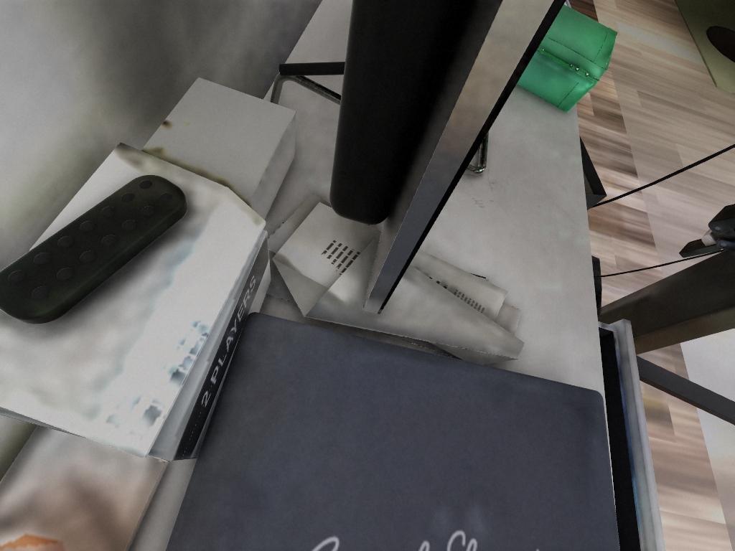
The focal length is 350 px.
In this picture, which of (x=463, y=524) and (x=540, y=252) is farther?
(x=540, y=252)

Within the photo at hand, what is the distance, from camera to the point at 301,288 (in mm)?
311

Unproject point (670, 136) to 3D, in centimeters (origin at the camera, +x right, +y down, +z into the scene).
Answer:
(153.1, -70.1, 175.8)

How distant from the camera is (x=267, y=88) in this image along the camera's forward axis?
0.619 m

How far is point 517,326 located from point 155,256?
334mm

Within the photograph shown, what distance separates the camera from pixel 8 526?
0.215m

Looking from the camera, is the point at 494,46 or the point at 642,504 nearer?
the point at 494,46

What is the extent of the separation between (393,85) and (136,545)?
0.331 meters

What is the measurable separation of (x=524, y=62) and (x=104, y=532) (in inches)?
13.20

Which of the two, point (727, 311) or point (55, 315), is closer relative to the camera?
point (55, 315)

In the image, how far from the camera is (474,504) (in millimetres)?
247

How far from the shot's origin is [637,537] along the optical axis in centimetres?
54.3

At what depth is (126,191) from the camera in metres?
0.223

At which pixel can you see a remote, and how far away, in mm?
(146, 206), 222 mm

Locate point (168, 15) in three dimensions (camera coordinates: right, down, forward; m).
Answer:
(-0.172, -0.224, 0.300)

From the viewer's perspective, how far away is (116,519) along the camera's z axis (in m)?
0.227

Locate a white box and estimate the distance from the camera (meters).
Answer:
[201, 427], 0.224 meters

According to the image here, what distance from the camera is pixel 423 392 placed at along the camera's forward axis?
0.271 m

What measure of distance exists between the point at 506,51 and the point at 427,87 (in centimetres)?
9.9

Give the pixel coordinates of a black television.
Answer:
(390, 169)
